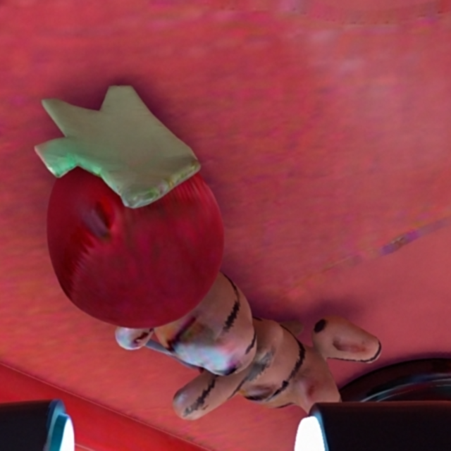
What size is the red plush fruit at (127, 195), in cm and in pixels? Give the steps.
Real span ~ 5.7 cm
Edges: (107, 91), (153, 327)
Apparent span = sqrt((153 - 107)**2 + (327 - 91)**2) = 240 px
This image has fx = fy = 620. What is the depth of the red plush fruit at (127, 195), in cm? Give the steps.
Distance = focal length * real span / apparent span = 620 * 5.7 / 240 = 14.7 cm
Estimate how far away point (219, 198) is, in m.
0.18
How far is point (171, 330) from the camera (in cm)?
18.0
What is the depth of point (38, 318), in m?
0.21
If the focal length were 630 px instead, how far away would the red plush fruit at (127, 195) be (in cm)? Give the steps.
Distance = focal length * real span / apparent span = 630 * 5.7 / 240 = 15.0 cm
